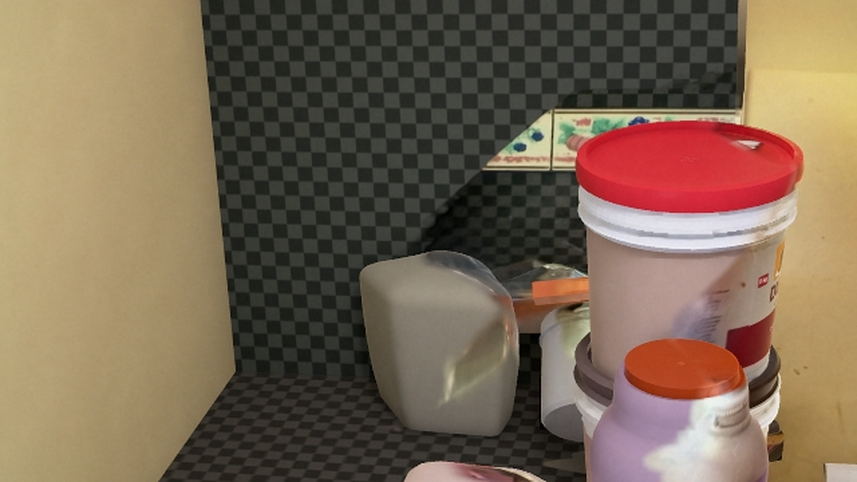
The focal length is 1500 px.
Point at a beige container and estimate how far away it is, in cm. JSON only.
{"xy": [425, 308], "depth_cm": 168.7}
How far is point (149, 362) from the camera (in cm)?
162.5
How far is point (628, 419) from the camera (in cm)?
125.2
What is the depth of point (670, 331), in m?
1.346
